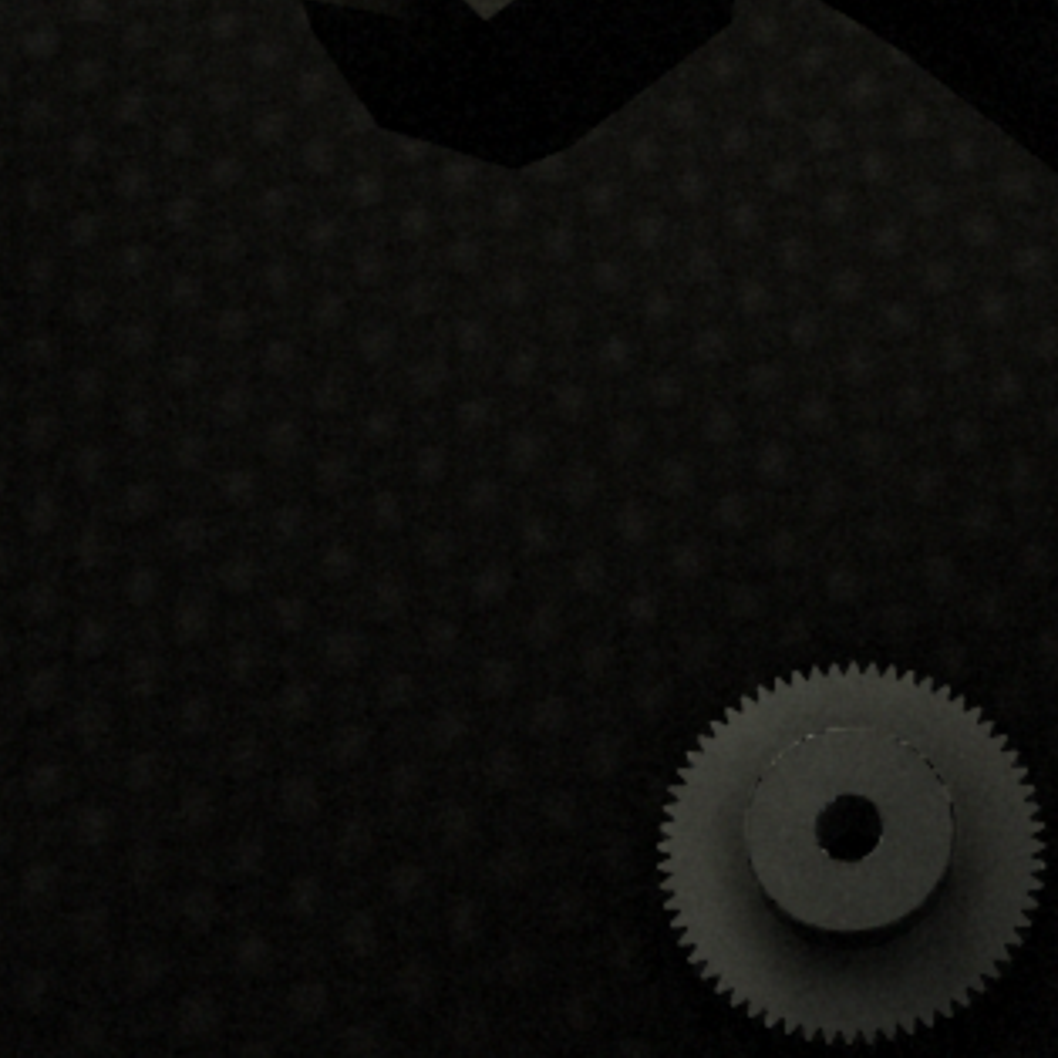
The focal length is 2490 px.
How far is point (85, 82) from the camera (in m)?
0.479
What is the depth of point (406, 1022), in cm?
39.8
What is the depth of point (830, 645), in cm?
42.7
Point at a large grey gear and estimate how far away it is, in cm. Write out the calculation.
Position in the image: (965, 911)
Opposite edges: (660, 859), (1043, 859)
Size in pixels = 1043 - 660 = 383 px
Real size ≈ 6.2 cm
Depth = focal length · real size / size in pixels = 2490 · 6.2 / 383 = 40.3 cm
